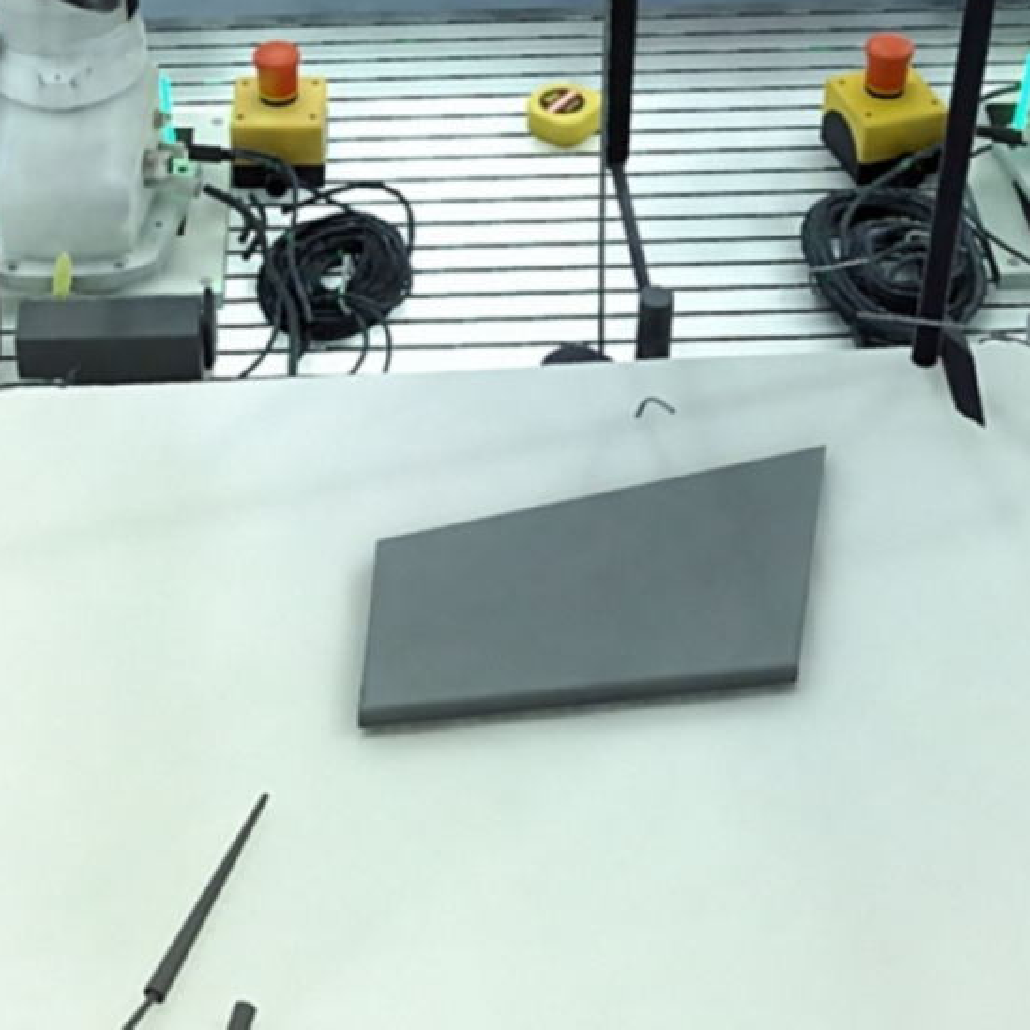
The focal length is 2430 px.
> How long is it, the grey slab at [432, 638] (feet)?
0.8 ft
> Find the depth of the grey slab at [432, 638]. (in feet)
4.5 ft
